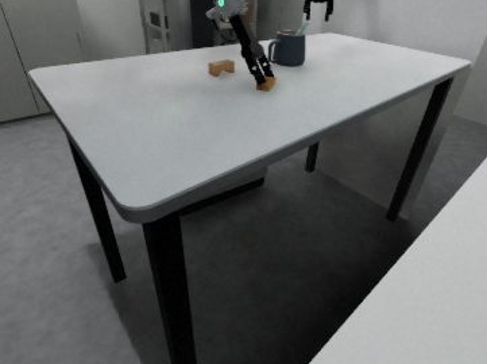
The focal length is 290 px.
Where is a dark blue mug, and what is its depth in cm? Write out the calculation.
Pixel: (285, 55)
Opposite edges: (268, 45), (306, 51)
Apparent span = sqrt((306 - 268)**2 + (51 - 45)**2) = 38 px
Physical span ~ 10.6 cm
Depth = focal length * physical span / apparent span = 290 * 10.6 / 38 = 80.9 cm
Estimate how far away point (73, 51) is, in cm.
200.1
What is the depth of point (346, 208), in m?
1.420
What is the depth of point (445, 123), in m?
1.118
